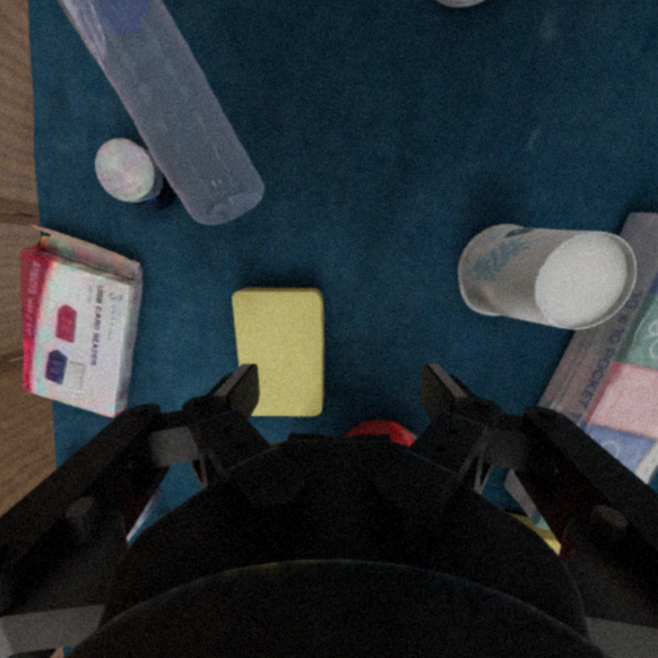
### At what distance from the camera does the yellow sponge at column 278, row 319 appear? Answer in a sentence.
The distance between the lens and the yellow sponge at column 278, row 319 is 22.2 cm.

### Is distance camera to the translucent plastic bottle at column 213, row 188 smaller than 30 cm? Yes or no?
yes

### how far between the yellow sponge at column 278, row 319 and the translucent plastic bottle at column 213, row 188
Answer in a sentence.
The real-world distance between the yellow sponge at column 278, row 319 and the translucent plastic bottle at column 213, row 188 is approximately 9.9 cm.

### From the camera, how far is the white paper cup at column 546, row 275? Answer in a sentence.
From the viewpoint of this photo, the white paper cup at column 546, row 275 is 15.3 cm away.

